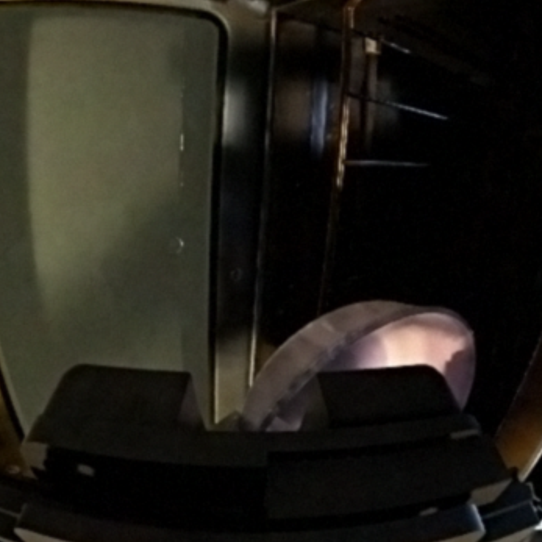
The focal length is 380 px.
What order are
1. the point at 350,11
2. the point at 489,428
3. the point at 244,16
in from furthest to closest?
the point at 489,428 > the point at 244,16 > the point at 350,11

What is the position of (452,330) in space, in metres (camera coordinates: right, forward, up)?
(0.077, 0.147, -0.026)

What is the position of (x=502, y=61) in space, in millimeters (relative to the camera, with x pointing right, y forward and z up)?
(170, 208, 145)

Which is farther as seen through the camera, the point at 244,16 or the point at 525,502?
the point at 244,16

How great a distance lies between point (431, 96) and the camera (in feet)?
0.919

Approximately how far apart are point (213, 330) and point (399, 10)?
0.215 metres

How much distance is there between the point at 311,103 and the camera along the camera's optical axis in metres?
0.213

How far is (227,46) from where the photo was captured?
172 mm

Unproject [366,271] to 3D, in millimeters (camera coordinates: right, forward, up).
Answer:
(78, 305, -1)

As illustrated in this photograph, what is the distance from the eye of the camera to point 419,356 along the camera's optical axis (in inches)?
6.99

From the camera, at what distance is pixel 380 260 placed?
0.311m

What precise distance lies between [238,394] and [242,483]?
23.4 centimetres

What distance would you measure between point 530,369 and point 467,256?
318mm

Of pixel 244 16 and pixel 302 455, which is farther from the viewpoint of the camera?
pixel 244 16

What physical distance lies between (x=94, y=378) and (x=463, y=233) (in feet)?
1.344

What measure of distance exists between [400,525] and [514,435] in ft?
0.358

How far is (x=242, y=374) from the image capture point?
261 mm

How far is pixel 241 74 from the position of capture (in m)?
0.182

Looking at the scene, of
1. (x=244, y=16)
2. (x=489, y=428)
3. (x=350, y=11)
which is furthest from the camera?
(x=489, y=428)

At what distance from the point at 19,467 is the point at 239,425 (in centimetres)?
18.1

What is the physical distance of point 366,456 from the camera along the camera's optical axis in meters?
0.040

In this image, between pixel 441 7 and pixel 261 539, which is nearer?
pixel 261 539

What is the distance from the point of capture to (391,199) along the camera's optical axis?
293 mm
